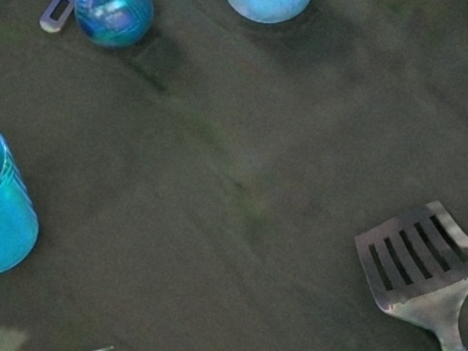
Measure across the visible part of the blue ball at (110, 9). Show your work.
Real size: about 5.5 cm
Endpoints: (74, 9), (153, 9)
Size in pixels = 153 - 74 = 79 px
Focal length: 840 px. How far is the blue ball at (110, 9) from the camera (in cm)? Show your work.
Depth = focal length * real size / size in pixels = 840 * 5.5 / 79 = 58.5 cm
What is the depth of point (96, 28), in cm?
60.3
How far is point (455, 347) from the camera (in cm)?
46.4
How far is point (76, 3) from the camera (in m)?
0.61
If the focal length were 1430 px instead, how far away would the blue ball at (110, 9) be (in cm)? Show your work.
Depth = focal length * real size / size in pixels = 1430 * 5.5 / 79 = 99.6 cm
